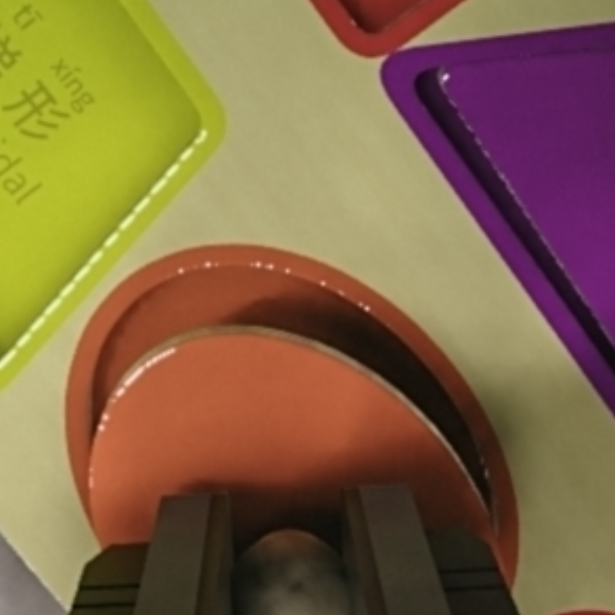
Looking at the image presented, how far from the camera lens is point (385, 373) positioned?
0.175m

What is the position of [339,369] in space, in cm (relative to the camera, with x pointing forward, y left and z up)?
(15.6, -0.3, -0.6)

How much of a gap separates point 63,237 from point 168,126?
0.017 meters

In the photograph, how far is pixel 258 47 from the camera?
0.163 meters

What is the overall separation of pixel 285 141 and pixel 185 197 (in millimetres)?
12

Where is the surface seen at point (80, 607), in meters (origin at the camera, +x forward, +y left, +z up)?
(0.139, 0.020, -0.027)

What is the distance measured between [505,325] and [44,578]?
5.9cm

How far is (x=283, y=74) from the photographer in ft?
0.536

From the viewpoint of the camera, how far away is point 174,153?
16.8 cm

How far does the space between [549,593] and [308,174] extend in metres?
0.056

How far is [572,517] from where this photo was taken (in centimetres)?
17.6

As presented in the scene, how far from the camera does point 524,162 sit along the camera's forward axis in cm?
16.6

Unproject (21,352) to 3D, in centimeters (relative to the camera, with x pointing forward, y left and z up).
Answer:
(16.9, 3.1, -0.5)

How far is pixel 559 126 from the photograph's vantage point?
0.166 meters

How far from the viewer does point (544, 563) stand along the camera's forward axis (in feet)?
0.580

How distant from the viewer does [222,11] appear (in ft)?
0.530

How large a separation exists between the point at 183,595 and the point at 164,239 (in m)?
0.049
